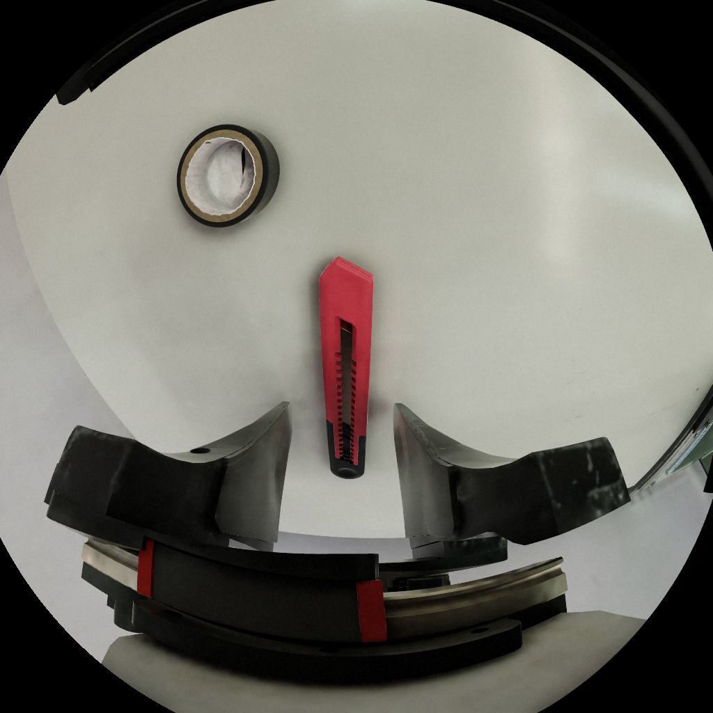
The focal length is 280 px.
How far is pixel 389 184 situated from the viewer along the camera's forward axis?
89 mm

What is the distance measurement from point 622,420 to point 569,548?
0.962 feet

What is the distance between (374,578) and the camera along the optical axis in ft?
0.079

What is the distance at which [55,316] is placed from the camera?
0.140 m

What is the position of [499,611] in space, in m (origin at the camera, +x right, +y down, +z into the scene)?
(0.019, 0.034, 0.022)

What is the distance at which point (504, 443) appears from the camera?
177mm

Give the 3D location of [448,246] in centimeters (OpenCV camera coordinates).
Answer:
(3.8, -4.5, 10.2)

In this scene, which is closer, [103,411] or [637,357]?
[637,357]

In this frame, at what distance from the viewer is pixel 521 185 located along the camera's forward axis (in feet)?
0.267

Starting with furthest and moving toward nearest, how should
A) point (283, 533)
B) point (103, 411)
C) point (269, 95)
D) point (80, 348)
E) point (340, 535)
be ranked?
point (283, 533) → point (340, 535) → point (103, 411) → point (80, 348) → point (269, 95)

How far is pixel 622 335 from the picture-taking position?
0.369ft

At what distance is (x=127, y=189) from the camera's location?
8.7 centimetres

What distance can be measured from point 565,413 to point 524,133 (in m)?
0.176

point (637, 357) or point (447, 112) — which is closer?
point (447, 112)

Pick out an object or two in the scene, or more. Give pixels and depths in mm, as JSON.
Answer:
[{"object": "red utility knife", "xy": [343, 346], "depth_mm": 127}, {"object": "black tape roll", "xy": [231, 160], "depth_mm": 82}]

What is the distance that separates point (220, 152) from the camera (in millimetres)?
79

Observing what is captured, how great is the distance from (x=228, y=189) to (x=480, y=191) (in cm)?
10.0

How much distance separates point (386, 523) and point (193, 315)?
295mm
